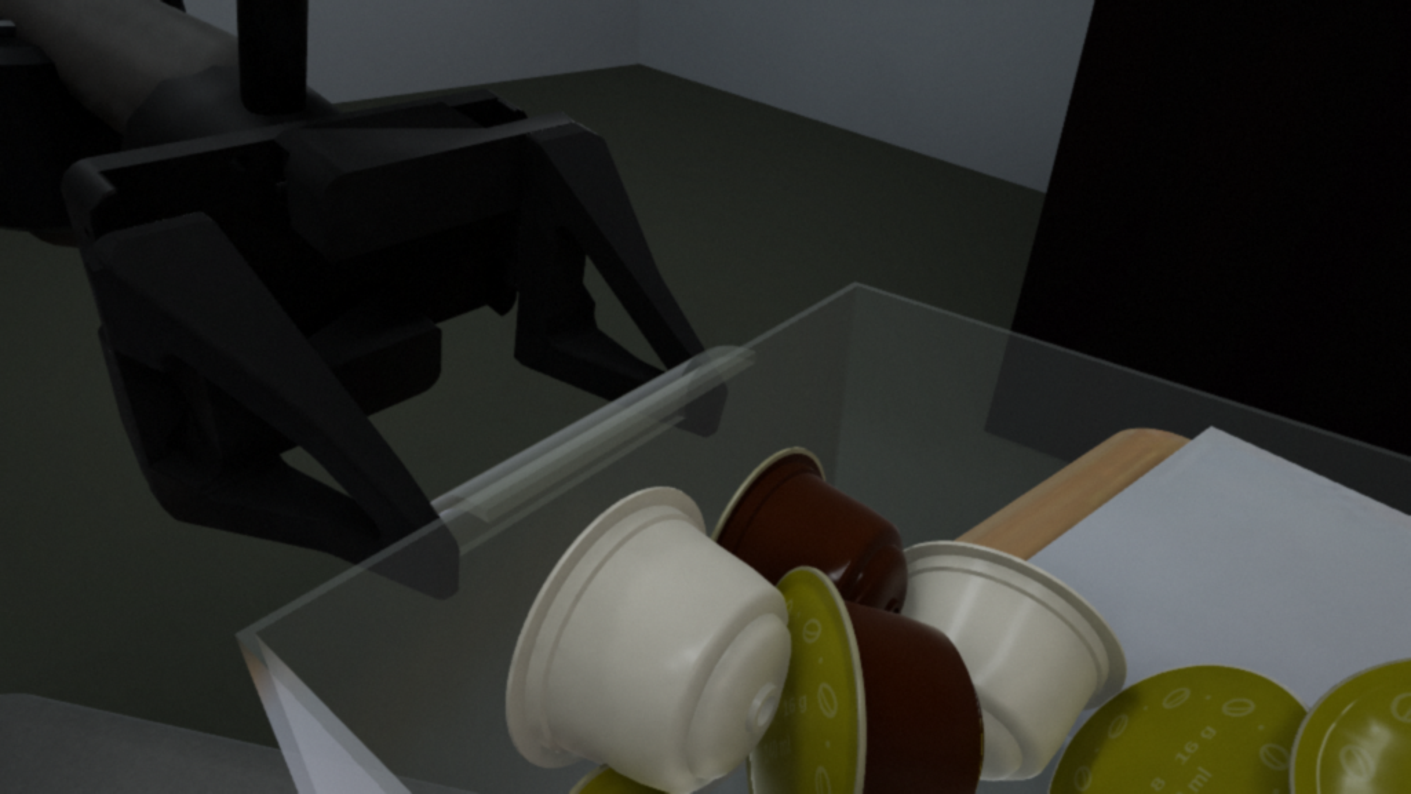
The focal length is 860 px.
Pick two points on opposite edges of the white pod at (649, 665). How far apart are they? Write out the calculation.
True size ≈ 5.3 cm
Edges: (622, 774), (691, 499)
Size in pixels = √((691 − 622)² + (774 − 499)²) = 284 px
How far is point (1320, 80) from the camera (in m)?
0.952
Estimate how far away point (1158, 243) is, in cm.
113.1
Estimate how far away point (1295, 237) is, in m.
1.027
